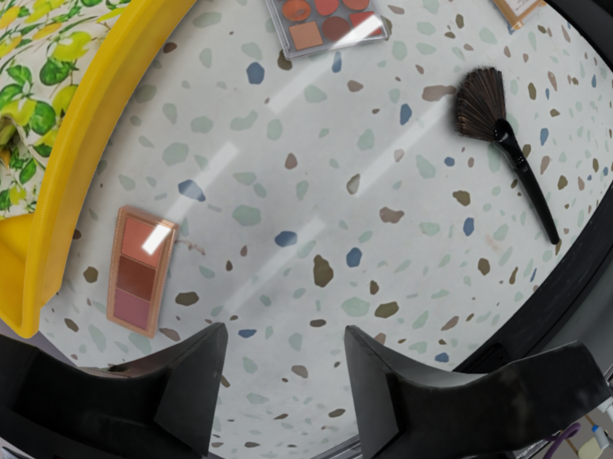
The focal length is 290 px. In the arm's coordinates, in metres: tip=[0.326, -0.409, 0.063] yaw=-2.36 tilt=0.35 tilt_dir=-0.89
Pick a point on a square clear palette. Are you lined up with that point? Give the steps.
Square clear palette: at (305, 26)
Where the gripper would land: (282, 264)
Error right in the picture ≈ 0.016 m
Error up in the picture ≈ 0.162 m
Picture right, in the arm's axes = (cos(yaw), sin(yaw)) = (cos(-2.36), sin(-2.36)) = (-0.710, -0.704)
Picture up, in the arm's axes = (-sin(yaw), cos(yaw)) = (0.704, -0.710)
Move = error right · picture right + error up · picture up = 0.016 · (-0.710, -0.704) + 0.162 · (0.704, -0.710) = (0.103, -0.126) m
New position = tip + move = (0.326, -0.409) + (0.103, -0.126) = (0.429, -0.535) m
Distance to move = √(0.103² + (-0.126)²) = 0.163 m
Lined up (within 0.02 m)? 0.163 ≥ 0.02, so no
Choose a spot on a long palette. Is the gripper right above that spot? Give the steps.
Long palette: at (135, 303)
Where the gripper would land: (282, 264)
Error right in the picture ≈ -0.117 m
Error up in the picture ≈ -0.028 m
Picture right, in the arm's axes = (cos(yaw), sin(yaw)) = (cos(-2.36), sin(-2.36)) = (-0.710, -0.704)
Picture up, in the arm's axes = (-sin(yaw), cos(yaw)) = (0.704, -0.710)
Move = error right · picture right + error up · picture up = -0.117 · (-0.710, -0.704) + (-0.028) · (0.704, -0.710) = (0.063, 0.102) m
New position = tip + move = (0.326, -0.409) + (0.063, 0.102) = (0.389, -0.307) m
Distance to move = √(0.063² + 0.102²) = 0.120 m
Lined up (within 0.02 m)? 0.120 ≥ 0.02, so no
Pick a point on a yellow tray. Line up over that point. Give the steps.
Yellow tray: at (13, 279)
Where the gripper would land: (282, 264)
Error right in the picture ≈ -0.245 m
Error up in the picture ≈ -0.004 m
Picture right, in the arm's axes = (cos(yaw), sin(yaw)) = (cos(-2.36), sin(-2.36)) = (-0.710, -0.704)
Picture up, in the arm's axes = (-sin(yaw), cos(yaw)) = (0.704, -0.710)
Move = error right · picture right + error up · picture up = -0.245 · (-0.710, -0.704) + (-0.004) · (0.704, -0.710) = (0.171, 0.175) m
New position = tip + move = (0.326, -0.409) + (0.171, 0.175) = (0.497, -0.234) m
Distance to move = √(0.171² + 0.175²) = 0.245 m
Lined up before the move (within 0.02 m)? 0.245 ≥ 0.02, so no
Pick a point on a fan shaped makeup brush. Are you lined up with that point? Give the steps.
Fan shaped makeup brush: at (486, 85)
Where the gripper would land: (282, 264)
Error right in the picture ≈ 0.151 m
Error up in the picture ≈ 0.141 m
Picture right, in the arm's axes = (cos(yaw), sin(yaw)) = (cos(-2.36), sin(-2.36)) = (-0.710, -0.704)
Picture up, in the arm's axes = (-sin(yaw), cos(yaw)) = (0.704, -0.710)
Move = error right · picture right + error up · picture up = 0.151 · (-0.710, -0.704) + 0.141 · (0.704, -0.710) = (-0.008, -0.206) m
New position = tip + move = (0.326, -0.409) + (-0.008, -0.206) = (0.318, -0.615) m
Distance to move = √((-0.008)² + (-0.206)²) = 0.206 m
Lined up (within 0.02 m)? 0.206 ≥ 0.02, so no
